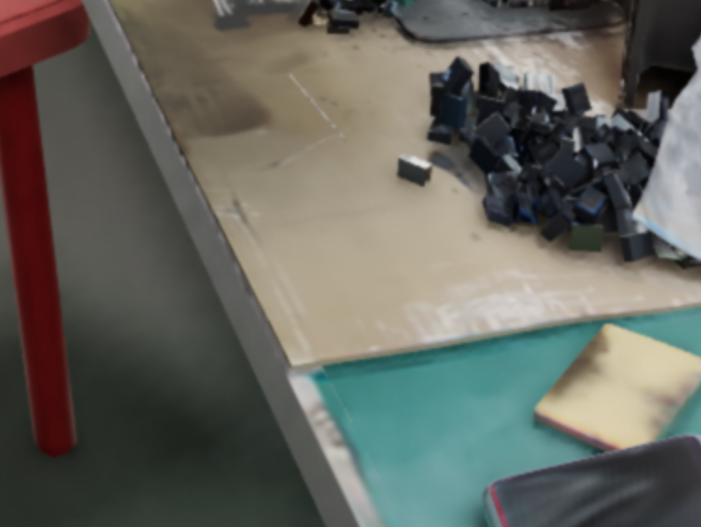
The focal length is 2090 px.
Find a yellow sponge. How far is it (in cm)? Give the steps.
Location: (630, 405)
Opposite edges: (569, 367), (678, 415)
Size in pixels = sqrt((678 - 569)**2 + (415 - 367)**2) = 119 px
Physical size ~ 4.3 cm
Distance from the camera = focal length * physical size / size in pixels = 2090 * 4.3 / 119 = 75.5 cm
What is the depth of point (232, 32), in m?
0.936
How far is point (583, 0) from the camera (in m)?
0.979
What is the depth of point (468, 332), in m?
0.746
